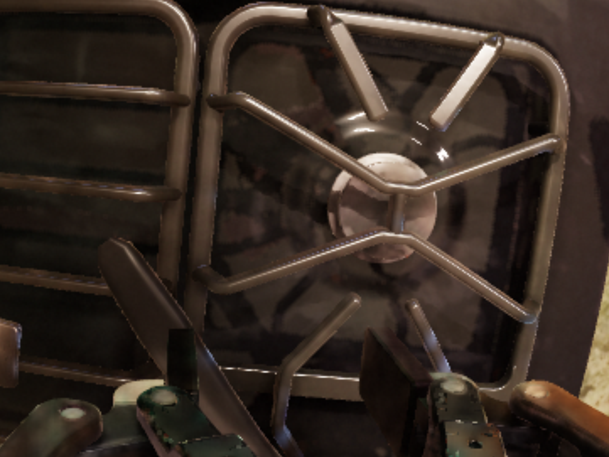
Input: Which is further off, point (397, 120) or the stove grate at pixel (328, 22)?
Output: Point (397, 120).
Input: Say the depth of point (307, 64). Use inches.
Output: About 15.2 inches.
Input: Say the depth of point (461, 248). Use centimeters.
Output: About 41.0 centimeters.
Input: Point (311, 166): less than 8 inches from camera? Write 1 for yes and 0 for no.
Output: 0
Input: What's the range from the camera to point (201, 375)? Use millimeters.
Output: About 292 millimeters.
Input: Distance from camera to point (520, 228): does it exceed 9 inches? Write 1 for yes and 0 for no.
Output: 1
